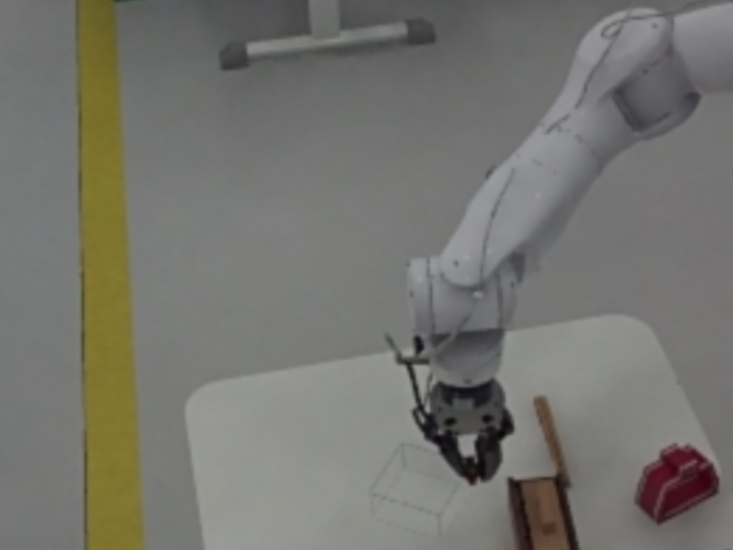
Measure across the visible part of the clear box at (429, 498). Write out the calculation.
True size: about 10.1 cm
Endpoints: (382, 470), (457, 515)
Size in pixels = sqrt((457 - 382)^2 + (515 - 470)^2) = 87 px
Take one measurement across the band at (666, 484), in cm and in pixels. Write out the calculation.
True size: about 9.4 cm
Endpoints: (635, 501), (709, 461)
Size in pixels = sqrt((709 - 635)^2 + (501 - 461)^2) = 84 px
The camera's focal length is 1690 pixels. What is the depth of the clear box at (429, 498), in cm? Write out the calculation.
Distance from the camera = focal length * true size / size in pixels = 1690 * 10.1 / 87 = 196.2 cm
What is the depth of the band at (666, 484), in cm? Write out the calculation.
Distance from the camera = focal length * true size / size in pixels = 1690 * 9.4 / 84 = 189.1 cm
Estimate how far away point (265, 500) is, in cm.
197.9
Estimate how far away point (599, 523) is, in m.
1.891
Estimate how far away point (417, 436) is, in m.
2.032
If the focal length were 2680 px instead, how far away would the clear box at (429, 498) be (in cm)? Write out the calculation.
Distance from the camera = focal length * true size / size in pixels = 2680 * 10.1 / 87 = 311.1 cm
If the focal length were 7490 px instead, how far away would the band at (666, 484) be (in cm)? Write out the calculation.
Distance from the camera = focal length * true size / size in pixels = 7490 * 9.4 / 84 = 838.2 cm
